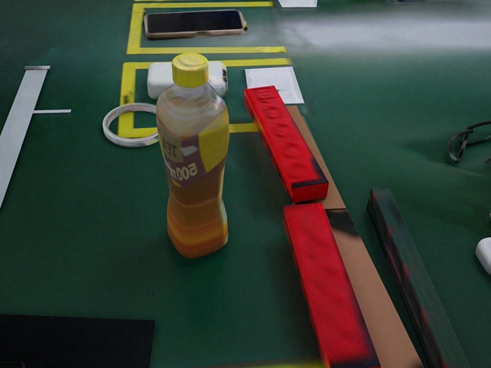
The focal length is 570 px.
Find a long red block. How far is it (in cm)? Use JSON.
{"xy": [341, 299], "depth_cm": 52.0}
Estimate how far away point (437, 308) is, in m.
0.526
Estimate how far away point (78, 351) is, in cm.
52.0
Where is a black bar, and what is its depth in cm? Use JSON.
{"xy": [390, 220], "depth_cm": 61.1}
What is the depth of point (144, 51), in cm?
94.2
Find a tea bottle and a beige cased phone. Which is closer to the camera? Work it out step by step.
Tea bottle: pixel (190, 117), depth ≈ 48.9 cm
Beige cased phone: pixel (219, 26), depth ≈ 99.1 cm
Compare the depths: 48.9 < 99.1
Closer: tea bottle
